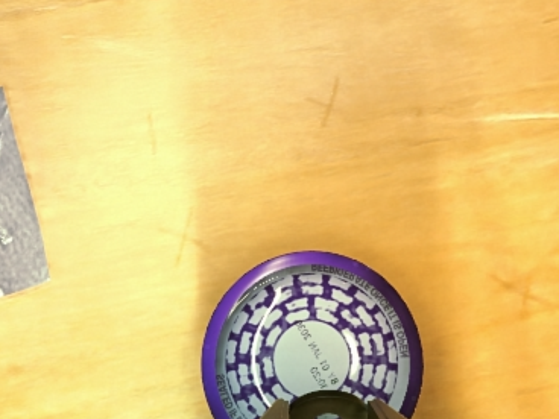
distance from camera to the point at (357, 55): 18.4 cm
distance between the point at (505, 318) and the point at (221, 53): 13.1 cm
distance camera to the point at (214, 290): 16.8 cm
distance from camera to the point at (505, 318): 16.2 cm
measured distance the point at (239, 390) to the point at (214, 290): 3.2 cm
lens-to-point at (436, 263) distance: 16.7 cm
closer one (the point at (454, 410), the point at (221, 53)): the point at (454, 410)
